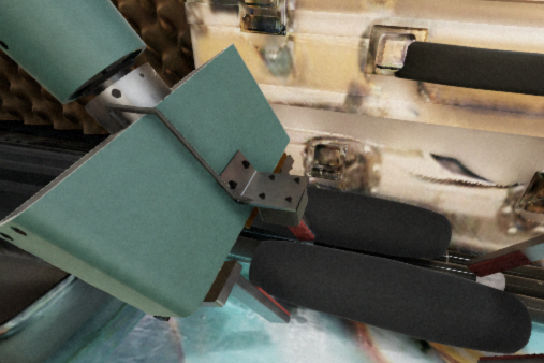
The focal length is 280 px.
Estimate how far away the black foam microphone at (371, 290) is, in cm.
20.3
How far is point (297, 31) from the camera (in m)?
0.213
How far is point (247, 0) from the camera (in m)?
0.201
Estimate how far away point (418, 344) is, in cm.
22.5
